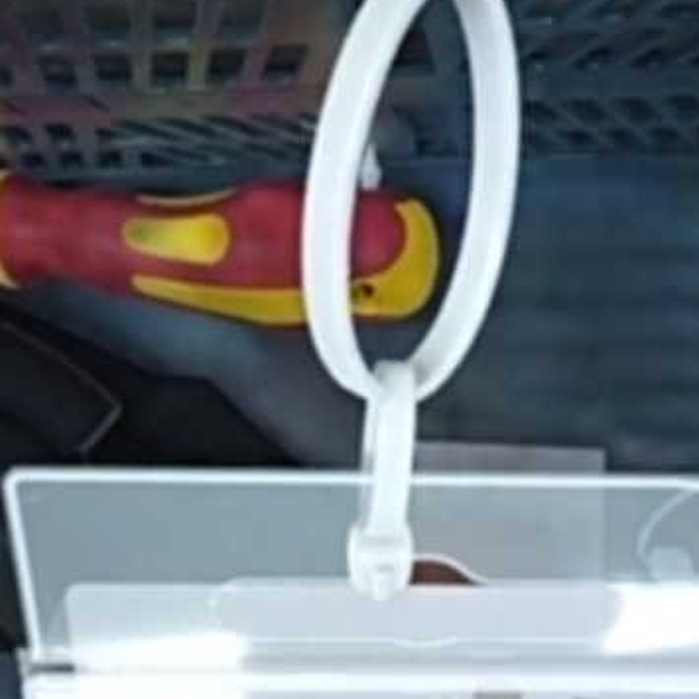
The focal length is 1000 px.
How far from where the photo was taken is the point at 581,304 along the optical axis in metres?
0.23

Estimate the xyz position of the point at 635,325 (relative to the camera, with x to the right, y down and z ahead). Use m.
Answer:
(0.065, -0.005, 0.224)

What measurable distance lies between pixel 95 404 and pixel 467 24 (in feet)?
0.51

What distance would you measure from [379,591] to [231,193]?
6.00 inches

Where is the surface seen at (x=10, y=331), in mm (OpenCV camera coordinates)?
(-68, -3, 209)

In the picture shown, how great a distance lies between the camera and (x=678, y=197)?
8.78 inches

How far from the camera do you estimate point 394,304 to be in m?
0.21

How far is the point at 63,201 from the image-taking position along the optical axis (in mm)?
222

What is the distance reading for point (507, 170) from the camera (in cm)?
6.8

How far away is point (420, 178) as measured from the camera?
232 mm

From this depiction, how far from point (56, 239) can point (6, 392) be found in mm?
37

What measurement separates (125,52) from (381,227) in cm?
7.3

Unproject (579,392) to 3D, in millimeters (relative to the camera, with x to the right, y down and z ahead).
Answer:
(53, 10, 226)

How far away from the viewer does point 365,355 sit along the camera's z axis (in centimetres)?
23.3

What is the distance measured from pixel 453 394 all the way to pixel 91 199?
0.09 metres

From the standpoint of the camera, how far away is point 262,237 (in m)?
0.20

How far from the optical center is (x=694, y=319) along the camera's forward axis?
8.74 inches
